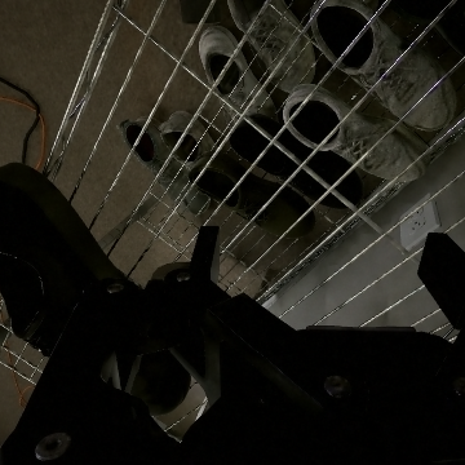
Pointing the fingers straight at the wire shoe rack at (85, 70) calls for a shift of 16.2 cm to the left and 6.4 cm up.
For the TCP to aim directly at point (65, 306), the required in-plane correction is 20.9 cm to the left and 14.2 cm down.
Measured along the approach axis, the fingertips are short of the wire shoe rack at (85, 70) by 18.6 cm.
For the fingertips to be even with point (65, 306), the arm must advance 15.0 cm.
